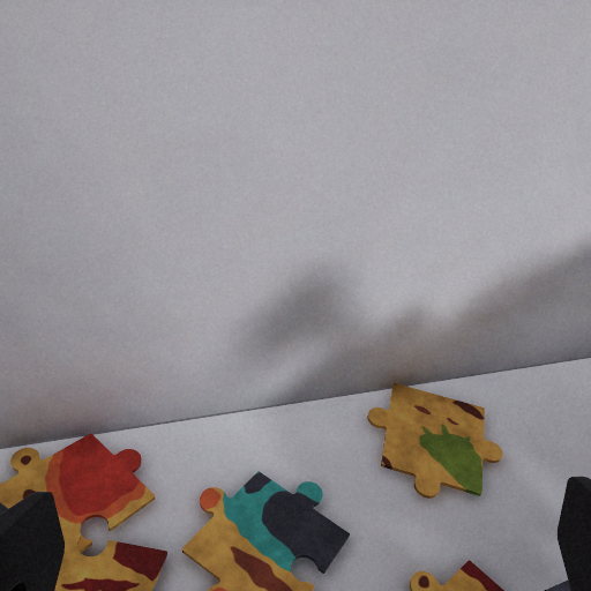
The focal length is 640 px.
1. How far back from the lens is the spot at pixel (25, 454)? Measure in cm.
31.1
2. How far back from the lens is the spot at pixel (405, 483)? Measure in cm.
32.9
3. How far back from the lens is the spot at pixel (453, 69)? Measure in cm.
25.4
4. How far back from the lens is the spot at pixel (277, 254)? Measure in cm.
28.9
